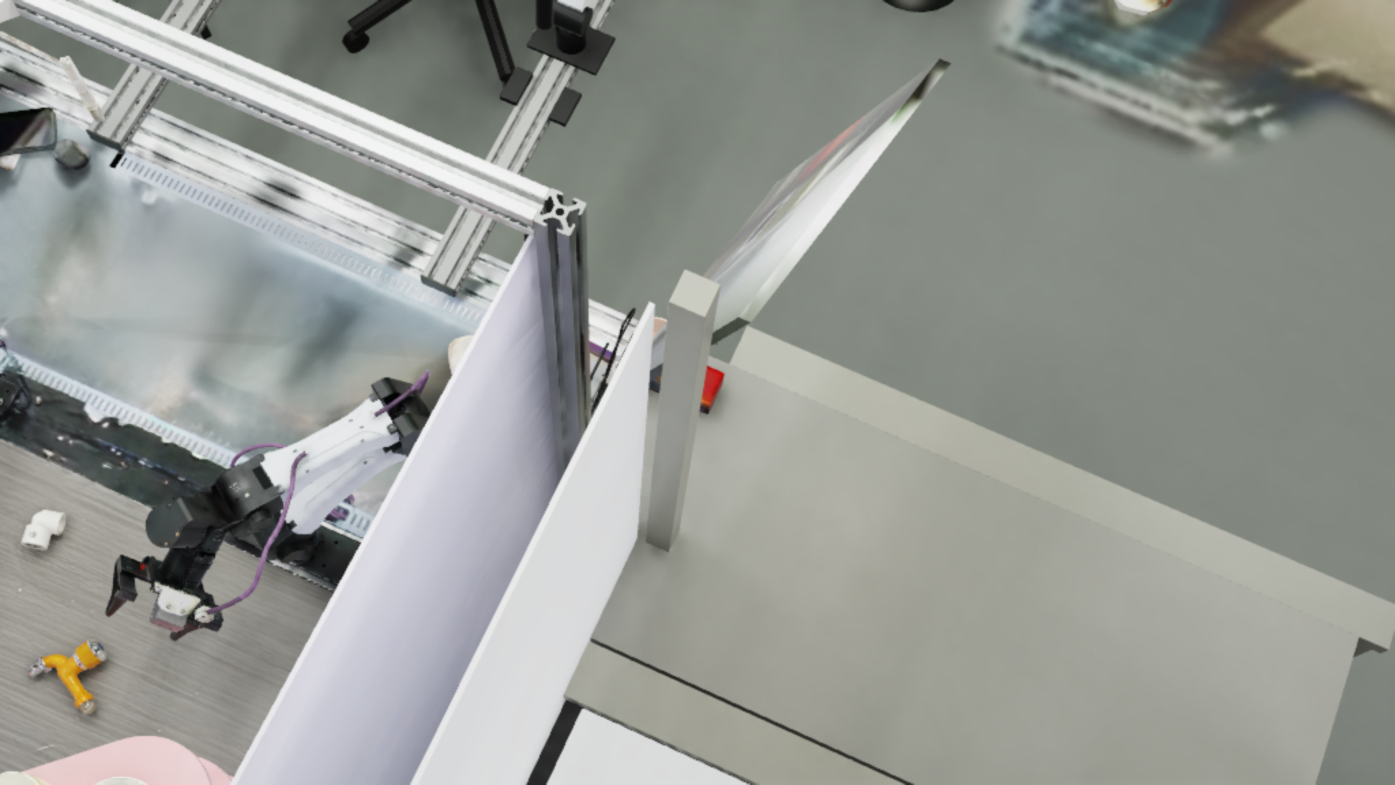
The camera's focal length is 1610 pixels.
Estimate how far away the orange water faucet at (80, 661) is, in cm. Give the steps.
Real span: about 7.8 cm
Opposite edges: (64, 685), (96, 640)
Span in pixels = sqrt((96 - 64)^2 + (685 - 640)^2) = 55 px
Depth = focal length * real span / span in pixels = 1610 * 7.8 / 55 = 228.3 cm
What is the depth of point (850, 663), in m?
2.449
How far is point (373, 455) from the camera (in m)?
2.270
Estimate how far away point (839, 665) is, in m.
2.446
